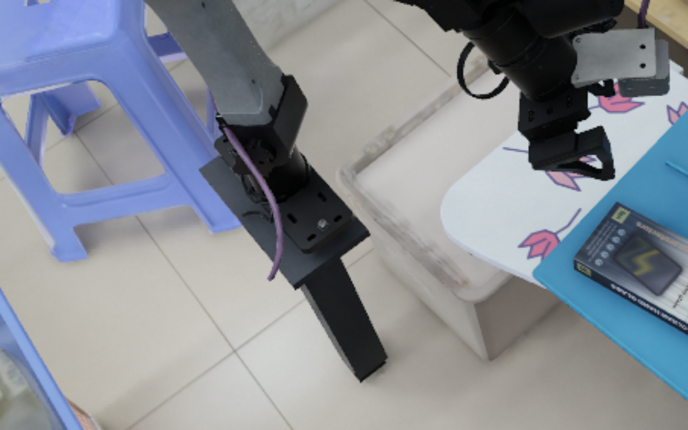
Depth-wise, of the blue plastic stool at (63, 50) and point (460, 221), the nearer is point (460, 221).
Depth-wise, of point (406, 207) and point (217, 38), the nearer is point (217, 38).
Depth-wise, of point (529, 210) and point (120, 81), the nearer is point (529, 210).
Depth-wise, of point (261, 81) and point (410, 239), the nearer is point (261, 81).
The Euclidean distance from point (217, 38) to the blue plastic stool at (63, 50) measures 588 mm.
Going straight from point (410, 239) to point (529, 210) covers 298 mm.
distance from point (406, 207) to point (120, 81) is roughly 448 mm
